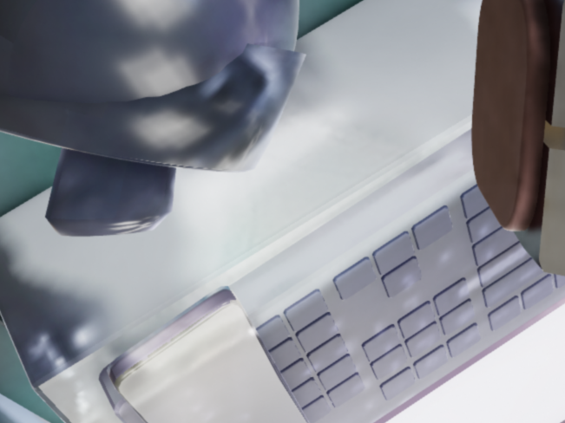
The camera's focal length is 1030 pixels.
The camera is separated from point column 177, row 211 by 43.5 cm.
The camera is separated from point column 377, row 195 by 42.2 cm.
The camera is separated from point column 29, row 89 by 24.0 cm.
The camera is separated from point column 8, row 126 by 24.3 cm.
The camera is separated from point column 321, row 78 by 45.7 cm.
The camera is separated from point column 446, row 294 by 46.8 cm.
